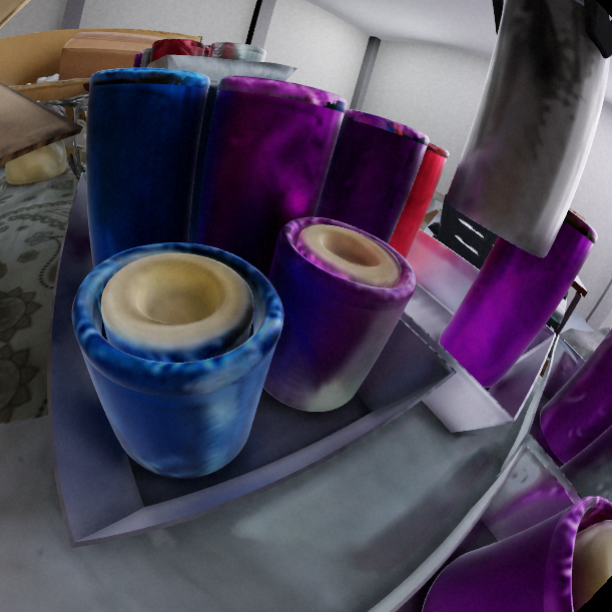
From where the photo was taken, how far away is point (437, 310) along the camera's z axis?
209 millimetres

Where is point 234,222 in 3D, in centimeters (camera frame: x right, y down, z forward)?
(-2.6, -3.1, 10.3)

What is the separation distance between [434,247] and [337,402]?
0.175 meters

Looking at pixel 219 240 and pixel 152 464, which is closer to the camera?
pixel 152 464

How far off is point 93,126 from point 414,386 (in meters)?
0.160

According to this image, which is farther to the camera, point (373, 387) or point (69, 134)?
point (373, 387)

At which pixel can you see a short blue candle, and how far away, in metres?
[187, 358], 0.053 metres

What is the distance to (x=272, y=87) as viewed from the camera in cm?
7.5

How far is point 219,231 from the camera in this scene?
0.107 m

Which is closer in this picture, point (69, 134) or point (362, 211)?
point (69, 134)

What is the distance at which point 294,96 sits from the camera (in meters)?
0.077

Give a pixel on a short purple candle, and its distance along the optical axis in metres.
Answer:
(338,297), 0.080 metres

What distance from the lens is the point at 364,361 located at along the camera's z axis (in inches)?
3.88

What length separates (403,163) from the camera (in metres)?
0.135

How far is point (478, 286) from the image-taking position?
0.144m

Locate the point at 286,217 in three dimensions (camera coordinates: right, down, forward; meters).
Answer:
(-0.007, -0.033, 0.106)

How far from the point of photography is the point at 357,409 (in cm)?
12.1

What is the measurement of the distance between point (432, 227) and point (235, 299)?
1137 mm

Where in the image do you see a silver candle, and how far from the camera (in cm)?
(541,175), 7.1 cm

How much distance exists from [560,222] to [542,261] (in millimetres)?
33
